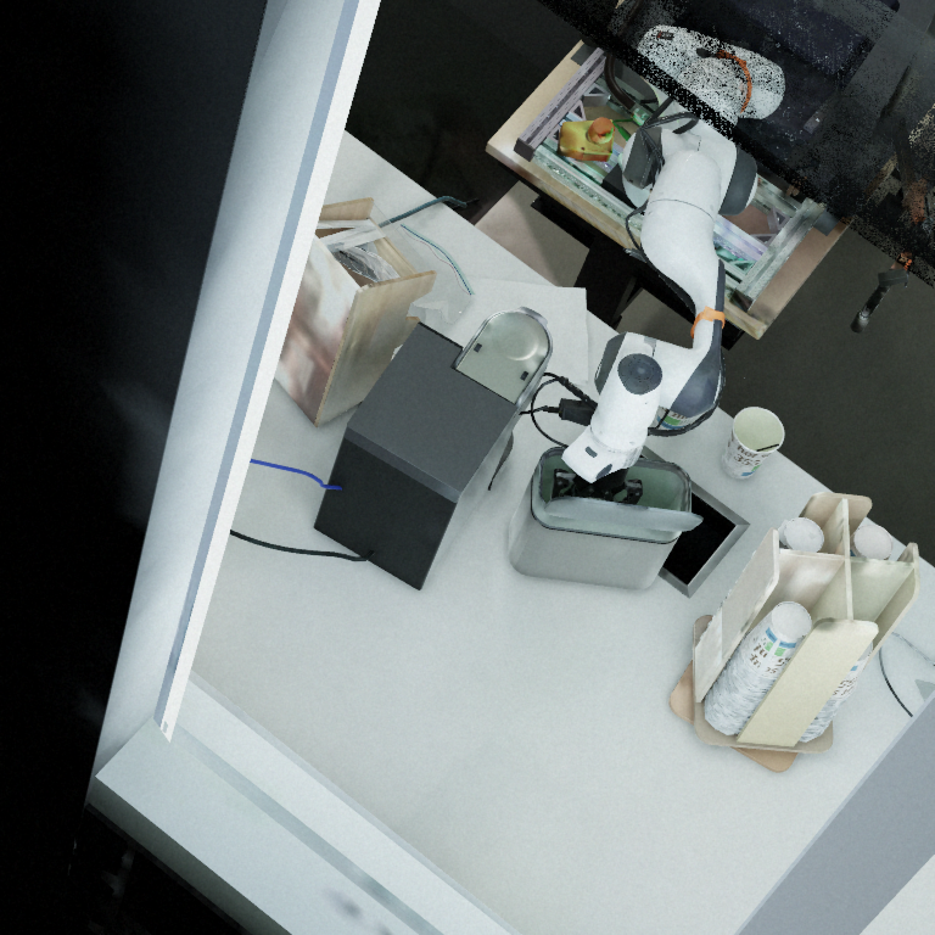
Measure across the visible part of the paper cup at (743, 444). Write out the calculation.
Physical size ≈ 12.6 cm
Opposite edges: (722, 466), (774, 414)
Size in pixels = √((774 − 722)² + (466 − 414)²) = 74 px
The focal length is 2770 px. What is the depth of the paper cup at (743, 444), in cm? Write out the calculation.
Depth = focal length × physical size / size in pixels = 2770 × 12.6 / 74 = 471.6 cm
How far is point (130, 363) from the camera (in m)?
3.091
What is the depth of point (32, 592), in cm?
368.0
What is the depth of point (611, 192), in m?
4.959
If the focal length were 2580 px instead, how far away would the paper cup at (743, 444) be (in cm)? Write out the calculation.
Depth = focal length × physical size / size in pixels = 2580 × 12.6 / 74 = 439.3 cm
